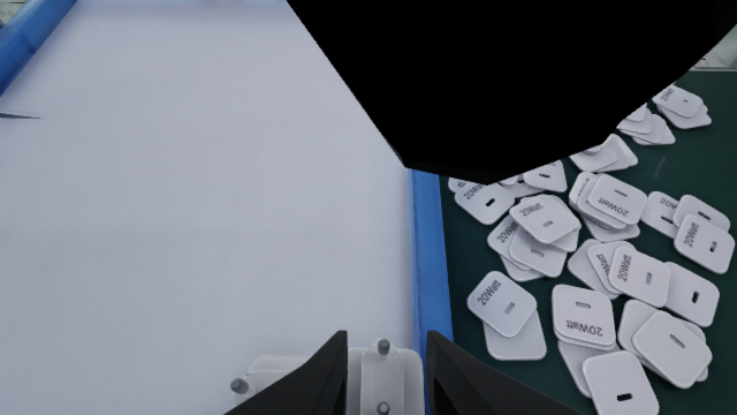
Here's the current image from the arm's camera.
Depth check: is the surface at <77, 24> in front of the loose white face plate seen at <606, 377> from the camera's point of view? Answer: no
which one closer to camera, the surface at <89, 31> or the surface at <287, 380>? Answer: the surface at <287, 380>
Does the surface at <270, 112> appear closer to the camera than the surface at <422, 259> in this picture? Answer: no
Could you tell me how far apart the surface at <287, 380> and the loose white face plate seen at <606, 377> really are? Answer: about 0.19 meters
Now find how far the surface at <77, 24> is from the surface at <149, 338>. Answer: about 0.32 meters
